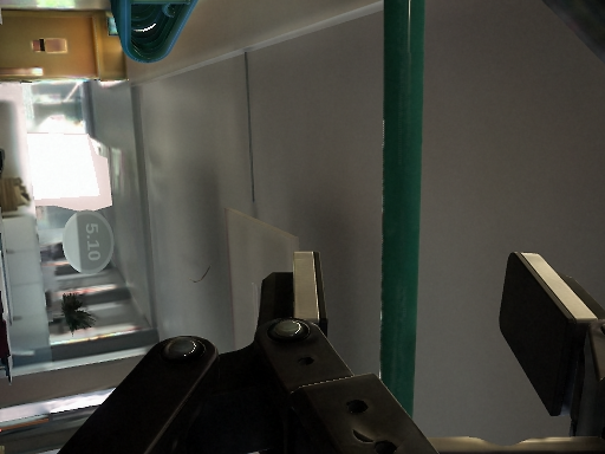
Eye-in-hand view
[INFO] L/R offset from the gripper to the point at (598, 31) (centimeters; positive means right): 13.0
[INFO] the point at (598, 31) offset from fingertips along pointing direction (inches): 8.0
